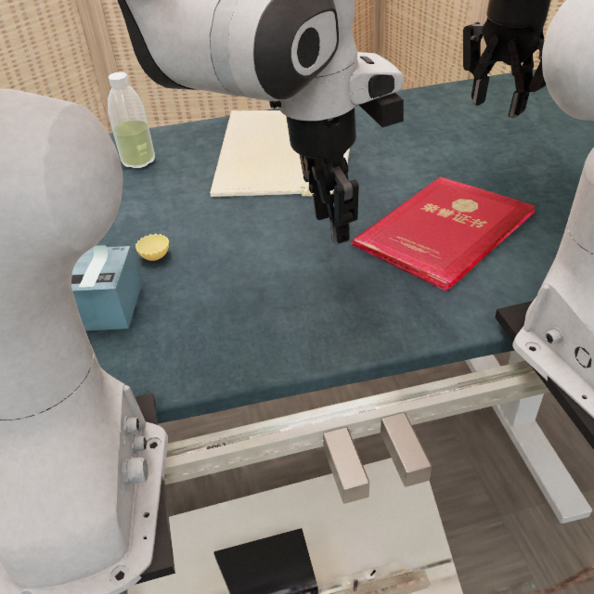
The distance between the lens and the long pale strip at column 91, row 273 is 0.763 m.
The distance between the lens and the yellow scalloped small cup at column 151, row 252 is 0.900 m.
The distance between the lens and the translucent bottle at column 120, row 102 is 1.012 m.
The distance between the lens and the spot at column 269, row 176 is 1.026 m.
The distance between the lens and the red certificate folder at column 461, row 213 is 0.919 m.
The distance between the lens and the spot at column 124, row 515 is 0.546 m.
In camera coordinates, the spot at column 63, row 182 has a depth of 0.357 m.
